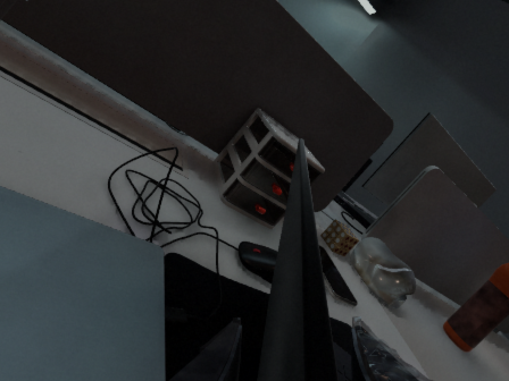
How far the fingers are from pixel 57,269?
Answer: 23.1 cm
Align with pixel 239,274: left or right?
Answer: left
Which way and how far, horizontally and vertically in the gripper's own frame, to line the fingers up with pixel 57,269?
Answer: left by 17.0 cm, down by 5.1 cm
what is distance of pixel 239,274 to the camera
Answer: 43.2 cm
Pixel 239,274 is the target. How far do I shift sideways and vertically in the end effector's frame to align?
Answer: left by 7.0 cm, down by 15.2 cm
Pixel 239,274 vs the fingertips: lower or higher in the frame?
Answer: higher
